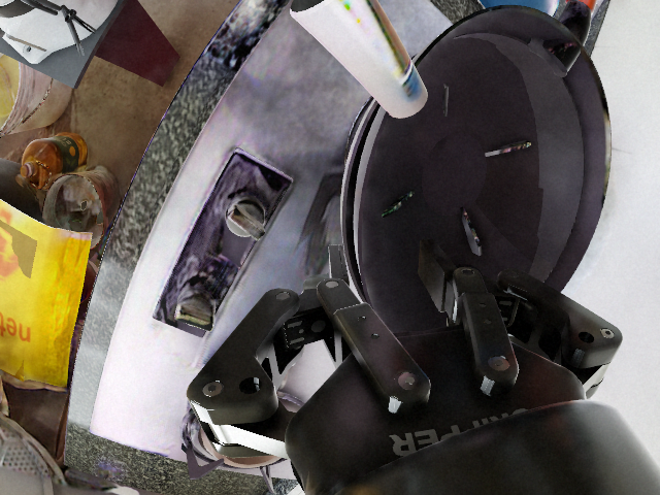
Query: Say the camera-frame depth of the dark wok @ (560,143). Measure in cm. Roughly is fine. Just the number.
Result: 29
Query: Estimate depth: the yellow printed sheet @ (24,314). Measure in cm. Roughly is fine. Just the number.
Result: 54
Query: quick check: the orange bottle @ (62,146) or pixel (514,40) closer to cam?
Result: pixel (514,40)
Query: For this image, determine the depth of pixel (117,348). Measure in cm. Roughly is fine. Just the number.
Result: 33
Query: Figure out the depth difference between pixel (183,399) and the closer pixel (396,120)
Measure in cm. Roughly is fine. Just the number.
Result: 14
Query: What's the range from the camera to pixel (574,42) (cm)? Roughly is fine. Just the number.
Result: 18
